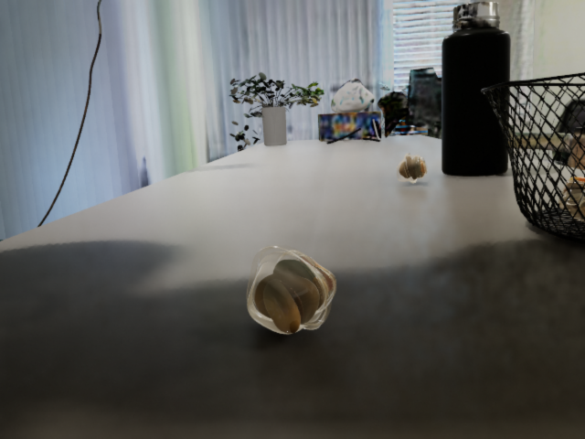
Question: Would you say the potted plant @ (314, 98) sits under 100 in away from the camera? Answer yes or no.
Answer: yes

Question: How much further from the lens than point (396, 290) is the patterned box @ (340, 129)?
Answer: 68.9 in

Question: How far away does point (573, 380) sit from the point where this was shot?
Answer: 7.3 in

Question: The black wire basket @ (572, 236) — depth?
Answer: 14.6 in

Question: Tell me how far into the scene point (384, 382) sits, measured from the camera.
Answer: 7.5 in

